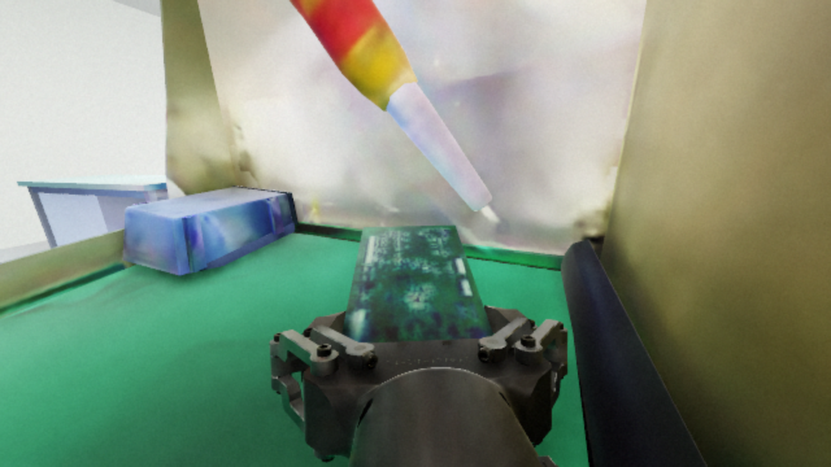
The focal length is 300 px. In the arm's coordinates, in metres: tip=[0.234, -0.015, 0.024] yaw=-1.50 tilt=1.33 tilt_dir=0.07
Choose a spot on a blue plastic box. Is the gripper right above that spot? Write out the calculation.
Blue plastic box: pixel (170, 249)
Spot straight below the gripper: (416, 362)
Gap right in the picture ~ -0.291 m
Gap up in the picture ~ 0.156 m
Picture right, in the arm's axes = (cos(yaw), sin(yaw)) = (cos(-1.50), sin(-1.50)) = (0.071, -0.997)
Picture up, in the arm's axes = (-sin(yaw), cos(yaw)) = (0.997, 0.071)
Move = gap right * picture right + gap up * picture up = -0.291 * (0.071, -0.997) + 0.156 * (0.997, 0.071) = (0.135, 0.301) m
New position = tip + move = (0.234, -0.015) + (0.135, 0.301) = (0.369, 0.286) m
Distance to move = sqrt(0.135**2 + 0.301**2) = 0.330 m
Lined up (within 0.02 m)? 0.330 >= 0.02, so no
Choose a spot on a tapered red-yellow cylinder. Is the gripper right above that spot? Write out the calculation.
Tapered red-yellow cylinder: pixel (357, 39)
Spot straight below the gripper: (416, 362)
Gap right in the picture ~ -0.042 m
Gap up in the picture ~ 0.112 m
Picture right, in the arm's axes = (cos(yaw), sin(yaw)) = (cos(-1.50), sin(-1.50)) = (0.071, -0.997)
Picture up, in the arm's axes = (-sin(yaw), cos(yaw)) = (0.997, 0.071)
Move = gap right * picture right + gap up * picture up = -0.042 * (0.071, -0.997) + 0.112 * (0.997, 0.071) = (0.109, 0.050) m
New position = tip + move = (0.234, -0.015) + (0.109, 0.050) = (0.343, 0.035) m
Distance to move = sqrt(0.109**2 + 0.050**2) = 0.120 m
Lined up (within 0.02 m)? 0.120 >= 0.02, so no
